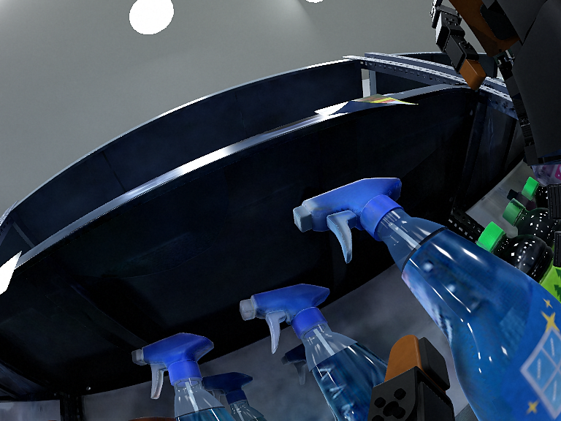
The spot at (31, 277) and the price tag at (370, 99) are 494 millimetres apart.
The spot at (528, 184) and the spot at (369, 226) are 307 millimetres apart.
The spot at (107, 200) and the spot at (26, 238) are 338 millimetres apart.
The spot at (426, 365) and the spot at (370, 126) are 302 millimetres apart.
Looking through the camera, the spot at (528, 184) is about 224 millimetres away.
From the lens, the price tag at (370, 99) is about 269 millimetres away.
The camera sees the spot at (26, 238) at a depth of 461 millimetres.
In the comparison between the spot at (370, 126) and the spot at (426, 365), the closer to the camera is the spot at (426, 365).
